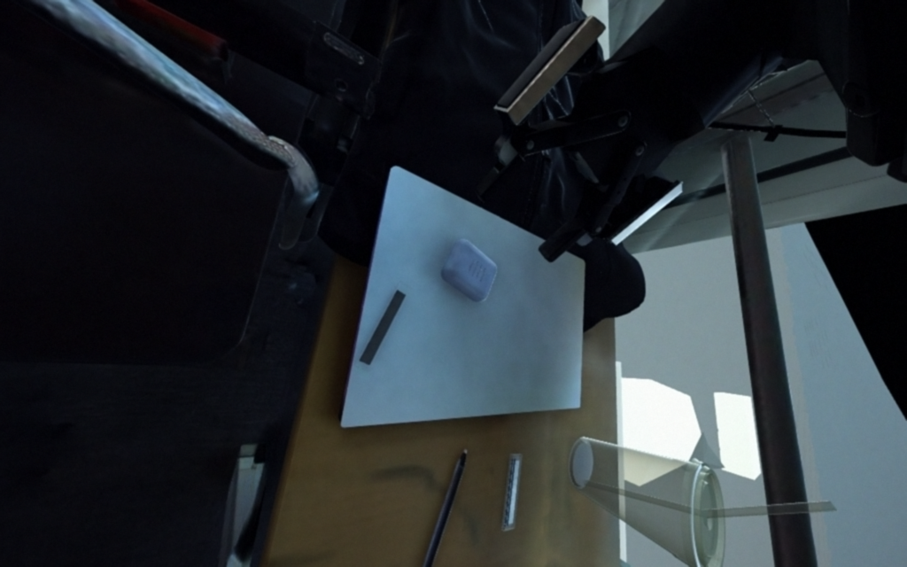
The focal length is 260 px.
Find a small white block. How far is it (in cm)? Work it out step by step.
Position in the image: (474, 270)
Edges: (448, 255), (491, 286)
Apparent size = √((491 − 448)² + (286 − 255)²) = 53 px
Real size ≈ 4.9 cm
Depth = focal length × real size / apparent size = 260 × 4.9 / 53 = 24.0 cm
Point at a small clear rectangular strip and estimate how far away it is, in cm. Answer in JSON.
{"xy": [512, 509], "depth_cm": 26.6}
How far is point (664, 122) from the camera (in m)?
0.17
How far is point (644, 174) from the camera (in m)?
0.20
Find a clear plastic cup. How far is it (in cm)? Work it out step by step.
Position in the image: (613, 485)
Edges: (620, 519), (663, 456)
Apparent size = √((663 − 620)² + (519 − 456)²) = 76 px
Real size ≈ 8.0 cm
Depth = focal length × real size / apparent size = 260 × 8.0 / 76 = 27.4 cm
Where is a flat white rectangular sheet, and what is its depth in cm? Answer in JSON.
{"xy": [471, 359], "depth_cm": 24.4}
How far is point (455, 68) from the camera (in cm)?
25.9
